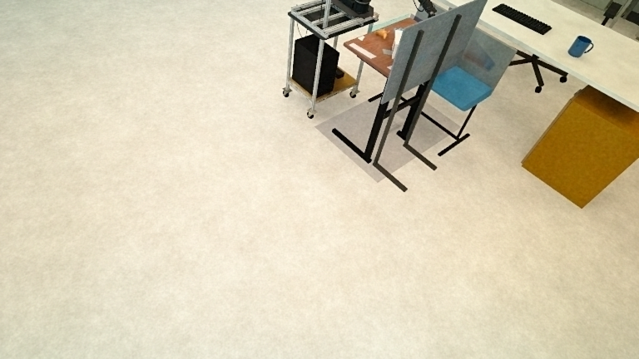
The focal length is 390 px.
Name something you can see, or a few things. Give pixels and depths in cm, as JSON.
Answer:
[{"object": "blue mug", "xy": [578, 48], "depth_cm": 219.0}, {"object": "black keyboard", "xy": [520, 19], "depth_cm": 241.7}]

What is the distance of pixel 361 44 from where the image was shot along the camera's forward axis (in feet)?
7.081

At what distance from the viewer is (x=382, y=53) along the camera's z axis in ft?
6.969

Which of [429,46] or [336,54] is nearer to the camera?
[429,46]

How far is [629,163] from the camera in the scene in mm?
2138

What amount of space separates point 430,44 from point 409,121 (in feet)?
2.210

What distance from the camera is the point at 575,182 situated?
2.414 metres

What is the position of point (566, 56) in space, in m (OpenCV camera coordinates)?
(1.422, -0.707, 2.223)

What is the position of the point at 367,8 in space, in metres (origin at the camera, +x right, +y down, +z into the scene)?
(0.288, -1.029, 2.322)

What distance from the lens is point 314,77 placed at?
97.62 inches

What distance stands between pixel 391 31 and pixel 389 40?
0.324ft

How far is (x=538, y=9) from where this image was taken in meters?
2.595

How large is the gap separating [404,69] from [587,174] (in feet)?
4.486

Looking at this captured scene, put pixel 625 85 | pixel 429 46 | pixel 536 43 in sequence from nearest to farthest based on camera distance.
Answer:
pixel 429 46
pixel 625 85
pixel 536 43

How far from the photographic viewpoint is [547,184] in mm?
2560

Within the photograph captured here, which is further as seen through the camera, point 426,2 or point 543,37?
point 543,37

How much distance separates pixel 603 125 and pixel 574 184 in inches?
16.97

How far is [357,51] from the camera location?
2104mm
